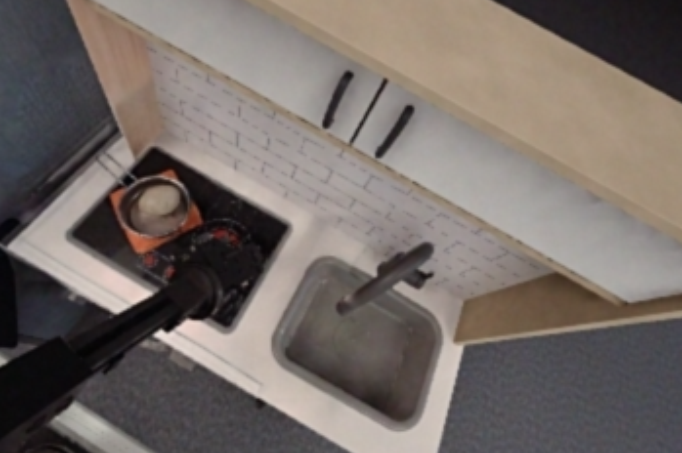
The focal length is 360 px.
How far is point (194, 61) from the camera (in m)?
0.354
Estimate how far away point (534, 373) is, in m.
1.258
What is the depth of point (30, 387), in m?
0.164
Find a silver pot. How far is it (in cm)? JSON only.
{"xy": [139, 221], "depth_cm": 54.9}
